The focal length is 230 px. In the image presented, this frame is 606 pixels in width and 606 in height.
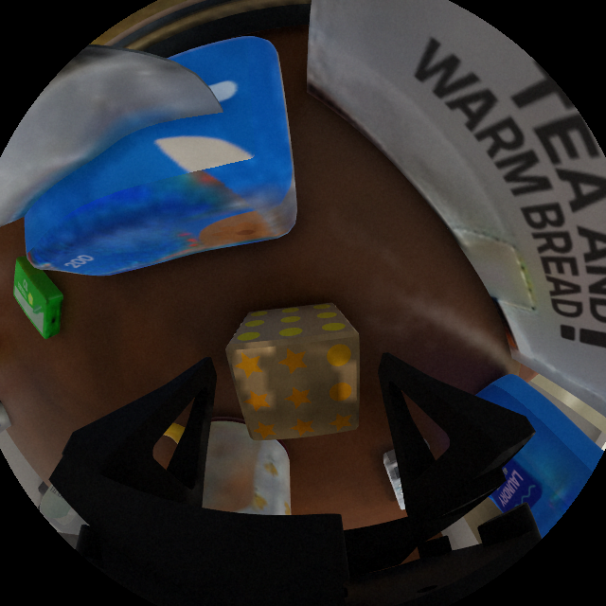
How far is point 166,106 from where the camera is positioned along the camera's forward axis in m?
0.039

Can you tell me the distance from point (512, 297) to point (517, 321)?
2.9 centimetres

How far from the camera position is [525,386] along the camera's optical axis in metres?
0.131

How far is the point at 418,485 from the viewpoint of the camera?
0.206 ft

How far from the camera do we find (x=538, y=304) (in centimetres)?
9.6

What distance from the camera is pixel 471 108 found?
5.1cm

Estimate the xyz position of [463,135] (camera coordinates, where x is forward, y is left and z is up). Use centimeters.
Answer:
(6.7, -7.2, 7.5)

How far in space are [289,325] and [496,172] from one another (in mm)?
124

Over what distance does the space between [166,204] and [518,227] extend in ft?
0.510

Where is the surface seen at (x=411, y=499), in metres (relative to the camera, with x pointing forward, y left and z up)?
(0.065, -0.046, -0.082)

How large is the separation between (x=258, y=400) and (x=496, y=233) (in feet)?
0.507

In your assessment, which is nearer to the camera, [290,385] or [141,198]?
[141,198]

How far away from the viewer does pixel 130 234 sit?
0.226 ft

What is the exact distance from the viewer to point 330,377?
0.091 metres

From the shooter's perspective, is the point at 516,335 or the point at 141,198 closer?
the point at 141,198

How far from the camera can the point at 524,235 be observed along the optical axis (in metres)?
0.079

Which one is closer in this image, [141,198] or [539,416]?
[141,198]
